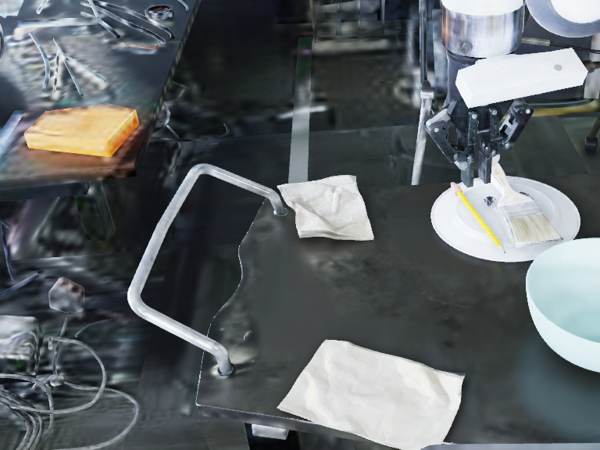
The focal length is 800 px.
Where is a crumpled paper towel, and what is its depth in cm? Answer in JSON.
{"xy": [328, 388], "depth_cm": 80.1}
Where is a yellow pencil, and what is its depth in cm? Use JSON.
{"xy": [473, 212], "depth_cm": 101.4}
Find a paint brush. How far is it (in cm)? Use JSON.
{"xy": [512, 209], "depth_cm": 100.4}
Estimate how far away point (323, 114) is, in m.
2.797
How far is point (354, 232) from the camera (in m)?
1.007
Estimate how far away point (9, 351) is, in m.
1.739
